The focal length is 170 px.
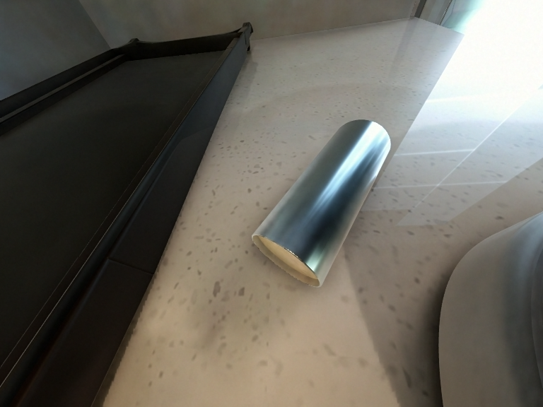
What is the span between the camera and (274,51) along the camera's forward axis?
28.4 centimetres

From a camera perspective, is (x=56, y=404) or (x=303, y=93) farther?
(x=303, y=93)

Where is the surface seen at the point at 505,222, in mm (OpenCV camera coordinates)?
(110, 9, 79)

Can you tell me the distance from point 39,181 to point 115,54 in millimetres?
302

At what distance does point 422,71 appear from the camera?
181 mm

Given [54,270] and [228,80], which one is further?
[228,80]

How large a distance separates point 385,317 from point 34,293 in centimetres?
13.8

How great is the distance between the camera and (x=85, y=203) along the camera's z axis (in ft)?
0.308

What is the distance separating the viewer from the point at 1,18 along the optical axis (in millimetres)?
228

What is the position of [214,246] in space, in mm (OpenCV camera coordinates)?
(-30, 22, 88)

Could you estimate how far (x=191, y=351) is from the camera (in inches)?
2.51

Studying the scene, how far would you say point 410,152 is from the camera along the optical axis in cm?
11.3

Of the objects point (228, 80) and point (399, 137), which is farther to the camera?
point (228, 80)

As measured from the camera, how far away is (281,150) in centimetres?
12.9

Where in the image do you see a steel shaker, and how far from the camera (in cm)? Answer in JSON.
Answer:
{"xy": [287, 234], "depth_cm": 5.4}

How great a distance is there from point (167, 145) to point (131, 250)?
0.187ft

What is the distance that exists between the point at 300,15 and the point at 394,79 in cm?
28.1

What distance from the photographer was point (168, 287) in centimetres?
7.8
